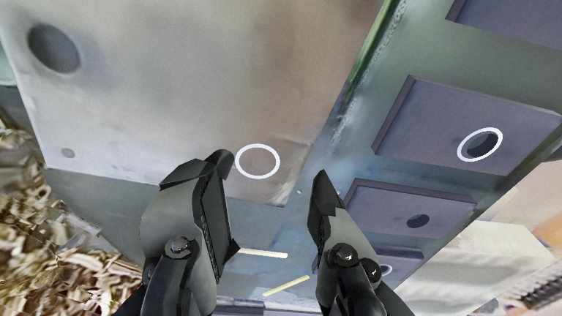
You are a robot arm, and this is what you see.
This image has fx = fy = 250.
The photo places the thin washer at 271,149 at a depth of 5.5 inches.
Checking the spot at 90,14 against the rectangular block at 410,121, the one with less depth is the spot at 90,14.
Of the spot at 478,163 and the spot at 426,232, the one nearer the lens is the spot at 478,163.
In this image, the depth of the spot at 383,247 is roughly 9.5 inches.
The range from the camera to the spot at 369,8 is 3.9 inches.
